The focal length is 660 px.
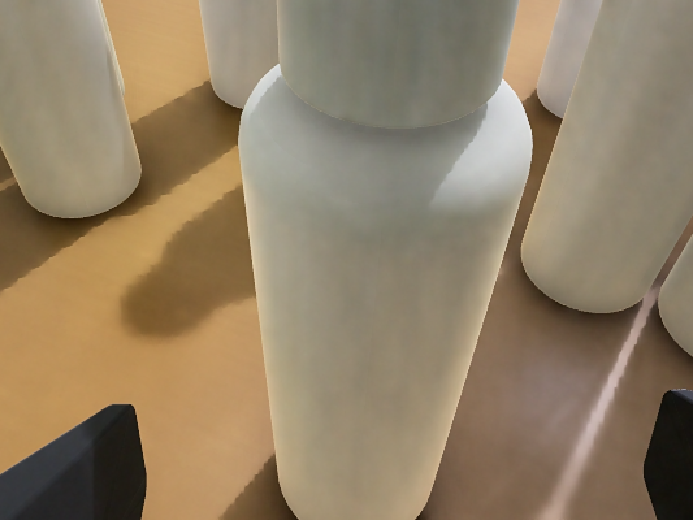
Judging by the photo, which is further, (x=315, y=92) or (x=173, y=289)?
(x=173, y=289)

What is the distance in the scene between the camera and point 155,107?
0.25m

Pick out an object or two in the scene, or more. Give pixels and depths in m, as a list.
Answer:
- white bottle [87,167]: 0.193 m

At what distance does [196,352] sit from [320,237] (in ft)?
0.37

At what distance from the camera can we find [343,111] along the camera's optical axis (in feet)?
0.22

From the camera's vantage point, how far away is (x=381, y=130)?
6.9 cm

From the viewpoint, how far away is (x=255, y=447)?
0.520 ft

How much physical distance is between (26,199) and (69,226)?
0.02 meters

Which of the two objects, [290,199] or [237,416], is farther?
[237,416]

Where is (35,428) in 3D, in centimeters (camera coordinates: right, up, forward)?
(-7.6, -4.1, 16.0)

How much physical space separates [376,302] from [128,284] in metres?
0.13

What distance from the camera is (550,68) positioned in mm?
242

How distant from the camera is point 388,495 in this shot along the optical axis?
0.12 metres

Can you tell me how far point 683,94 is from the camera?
0.13m

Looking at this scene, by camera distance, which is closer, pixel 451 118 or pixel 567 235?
pixel 451 118

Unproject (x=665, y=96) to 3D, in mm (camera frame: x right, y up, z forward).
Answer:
(65, 33, 135)

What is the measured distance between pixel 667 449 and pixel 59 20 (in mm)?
159

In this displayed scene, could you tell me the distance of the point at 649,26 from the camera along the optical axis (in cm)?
12.9
